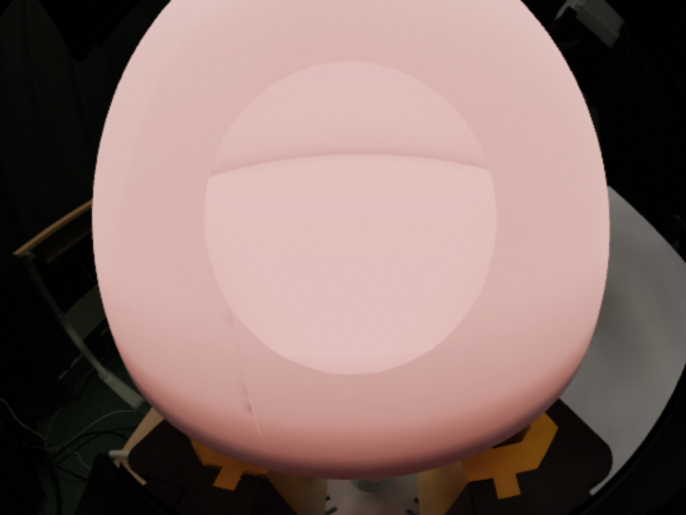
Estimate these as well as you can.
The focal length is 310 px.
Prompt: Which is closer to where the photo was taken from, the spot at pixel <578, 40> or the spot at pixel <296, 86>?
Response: spot at pixel <296, 86>

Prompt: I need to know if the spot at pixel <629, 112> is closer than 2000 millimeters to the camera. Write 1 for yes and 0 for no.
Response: 1

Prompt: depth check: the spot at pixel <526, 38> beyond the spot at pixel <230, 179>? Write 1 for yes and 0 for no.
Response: 0

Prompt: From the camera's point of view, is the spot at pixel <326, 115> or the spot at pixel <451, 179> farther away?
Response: spot at pixel <326, 115>

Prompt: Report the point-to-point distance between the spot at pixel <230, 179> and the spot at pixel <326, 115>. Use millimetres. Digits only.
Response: 37

